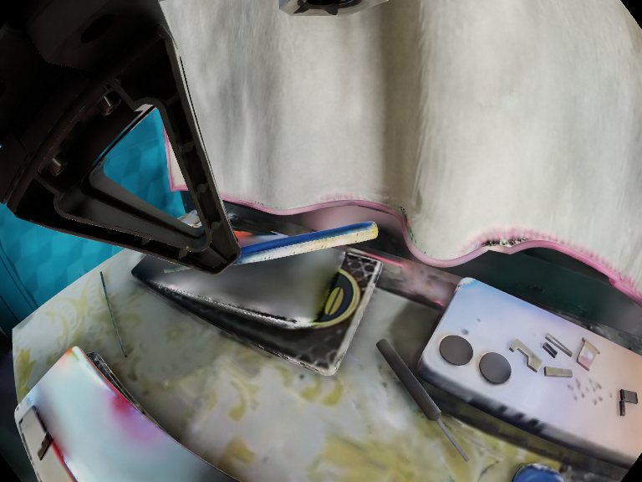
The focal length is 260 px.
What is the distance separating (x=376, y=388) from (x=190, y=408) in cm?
8.8

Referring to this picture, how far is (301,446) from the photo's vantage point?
0.085 metres

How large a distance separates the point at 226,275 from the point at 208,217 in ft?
0.317

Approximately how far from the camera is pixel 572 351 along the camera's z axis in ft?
0.287

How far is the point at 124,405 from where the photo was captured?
0.255ft

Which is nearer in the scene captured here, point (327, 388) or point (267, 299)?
point (327, 388)

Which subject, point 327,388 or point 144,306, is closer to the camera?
point 327,388

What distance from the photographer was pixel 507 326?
11.1 centimetres

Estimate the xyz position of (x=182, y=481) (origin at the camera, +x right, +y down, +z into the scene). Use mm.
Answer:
(-49, 85, 56)

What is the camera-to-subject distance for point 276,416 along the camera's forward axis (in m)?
0.097

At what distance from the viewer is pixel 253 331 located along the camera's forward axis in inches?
5.17

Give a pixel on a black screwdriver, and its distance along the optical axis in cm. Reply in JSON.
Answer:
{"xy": [396, 362], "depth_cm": 11.1}

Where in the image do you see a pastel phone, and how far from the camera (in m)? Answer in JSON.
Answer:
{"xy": [479, 366], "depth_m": 0.095}

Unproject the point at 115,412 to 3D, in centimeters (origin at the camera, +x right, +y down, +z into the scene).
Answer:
(-9.0, 7.5, 7.3)

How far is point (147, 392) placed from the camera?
3.92 inches

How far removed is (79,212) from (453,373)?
147 mm

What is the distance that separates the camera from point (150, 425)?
2.87 inches

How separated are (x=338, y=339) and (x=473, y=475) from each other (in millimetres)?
94

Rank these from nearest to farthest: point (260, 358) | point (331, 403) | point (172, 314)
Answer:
point (331, 403) → point (260, 358) → point (172, 314)
